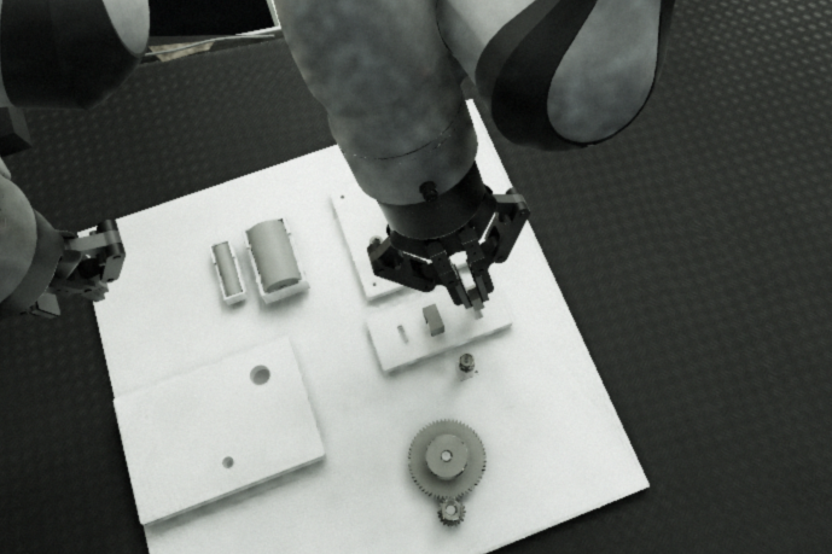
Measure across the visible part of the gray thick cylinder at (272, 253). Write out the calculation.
Actual size ≈ 5.9 cm
Edge pixels: (262, 222), (283, 285)
Size in pixels = sqrt((283 - 262)^2 + (285 - 222)^2) = 66 px
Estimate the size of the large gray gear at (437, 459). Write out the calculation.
Actual size ≈ 6.2 cm
Edge pixels: (408, 459), (486, 459)
Size in pixels = 486 - 408 = 78 px
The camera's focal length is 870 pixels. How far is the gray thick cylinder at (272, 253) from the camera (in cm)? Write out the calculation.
Distance = focal length * actual size / size in pixels = 870 * 5.9 / 66 = 77.8 cm
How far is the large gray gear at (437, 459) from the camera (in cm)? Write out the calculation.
Distance = focal length * actual size / size in pixels = 870 * 6.2 / 78 = 69.2 cm
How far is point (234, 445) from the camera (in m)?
0.70
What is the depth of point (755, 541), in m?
0.68
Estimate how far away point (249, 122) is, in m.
0.84
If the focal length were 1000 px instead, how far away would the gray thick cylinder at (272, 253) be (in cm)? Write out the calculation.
Distance = focal length * actual size / size in pixels = 1000 * 5.9 / 66 = 89.4 cm
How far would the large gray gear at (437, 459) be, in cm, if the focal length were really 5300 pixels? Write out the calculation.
Distance = focal length * actual size / size in pixels = 5300 * 6.2 / 78 = 421.3 cm
